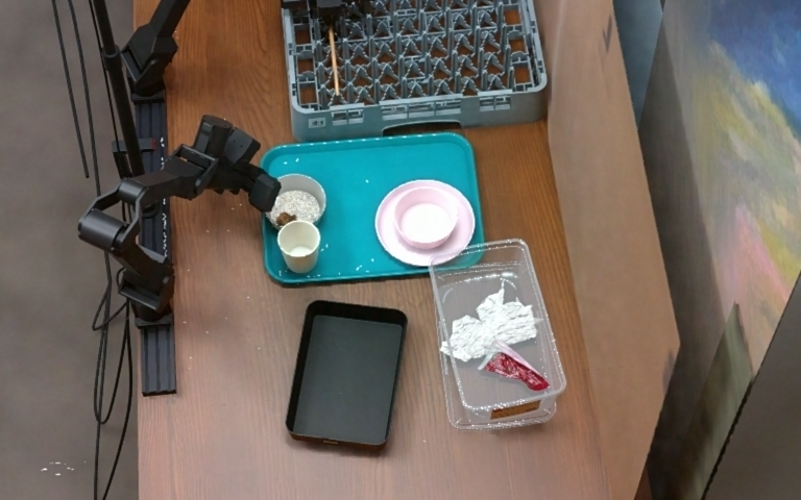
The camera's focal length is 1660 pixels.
Hey, how wide's the black bin seen at (355, 351)? Report lengths in cm. A rough figure will do.
=> 19 centimetres
Does the width of the pale pink bowl seen at (418, 215) exceed 5.3 centimetres? (yes/no)
=> yes
Quick one: depth of the white cup seen at (297, 241)? Report lengths in cm. A rough figure will do.
=> 309 centimetres
how far the red plastic wrapper seen at (500, 354) from the white cup seen at (297, 241)
Report lengths in cm. A rough figure will do.
=> 44 centimetres
